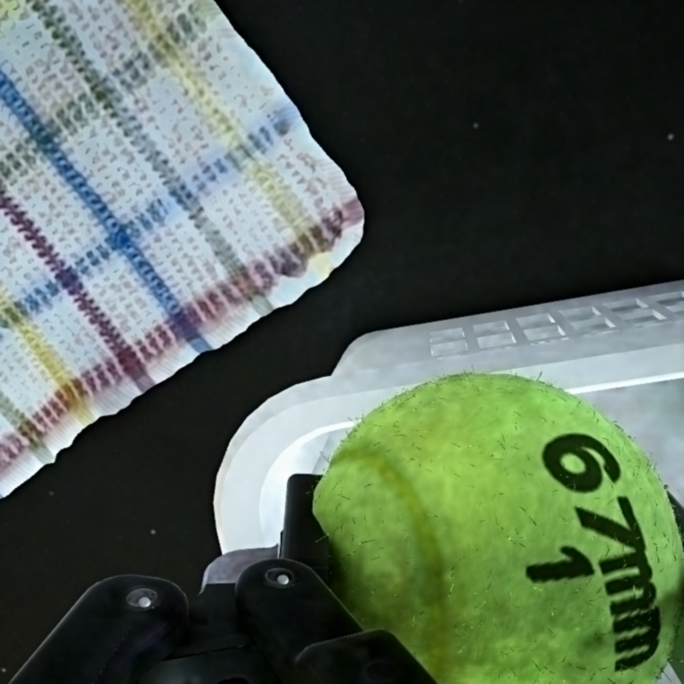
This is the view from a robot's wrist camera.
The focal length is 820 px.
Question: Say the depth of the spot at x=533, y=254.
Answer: Approx. 12.0 inches

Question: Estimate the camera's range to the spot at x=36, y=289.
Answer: Approx. 12.5 inches

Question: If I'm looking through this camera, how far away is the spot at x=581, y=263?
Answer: Approx. 11.9 inches

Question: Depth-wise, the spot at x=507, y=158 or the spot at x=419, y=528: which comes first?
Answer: The spot at x=419, y=528

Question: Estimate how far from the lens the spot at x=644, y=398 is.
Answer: Approx. 12.3 inches

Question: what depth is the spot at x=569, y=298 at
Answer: Approx. 12.1 inches

